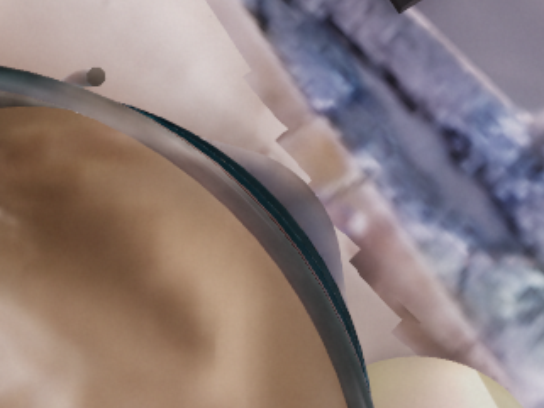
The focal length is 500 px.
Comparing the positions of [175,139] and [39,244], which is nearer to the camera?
[175,139]

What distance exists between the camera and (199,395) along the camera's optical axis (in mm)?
229

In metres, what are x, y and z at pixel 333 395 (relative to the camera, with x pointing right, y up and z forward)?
(0.028, -0.080, 0.226)

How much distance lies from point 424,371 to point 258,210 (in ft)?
1.311

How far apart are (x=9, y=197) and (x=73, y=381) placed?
81mm

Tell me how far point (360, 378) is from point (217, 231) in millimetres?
88

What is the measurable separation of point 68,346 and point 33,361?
1.5 centimetres

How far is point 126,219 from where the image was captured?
227 mm

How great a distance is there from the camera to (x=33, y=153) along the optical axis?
234 millimetres

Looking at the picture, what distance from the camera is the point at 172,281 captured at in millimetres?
226

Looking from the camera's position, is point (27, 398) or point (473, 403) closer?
point (27, 398)

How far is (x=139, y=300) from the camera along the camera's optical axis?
0.228m

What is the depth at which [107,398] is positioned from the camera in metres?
0.235

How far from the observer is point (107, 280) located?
0.229m

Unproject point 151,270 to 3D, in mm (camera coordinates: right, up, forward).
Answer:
(-48, -26, 226)

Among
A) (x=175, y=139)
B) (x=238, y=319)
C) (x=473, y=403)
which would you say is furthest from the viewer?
(x=473, y=403)

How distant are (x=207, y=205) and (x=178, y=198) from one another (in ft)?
0.041

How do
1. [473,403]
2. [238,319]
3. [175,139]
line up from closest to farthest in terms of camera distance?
[175,139] < [238,319] < [473,403]

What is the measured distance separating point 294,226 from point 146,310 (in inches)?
2.75

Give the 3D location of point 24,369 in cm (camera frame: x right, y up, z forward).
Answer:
(-9.7, -6.5, 23.7)

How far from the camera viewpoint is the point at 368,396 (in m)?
0.167

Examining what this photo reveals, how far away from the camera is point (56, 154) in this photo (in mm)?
232

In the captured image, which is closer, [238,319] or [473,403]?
[238,319]
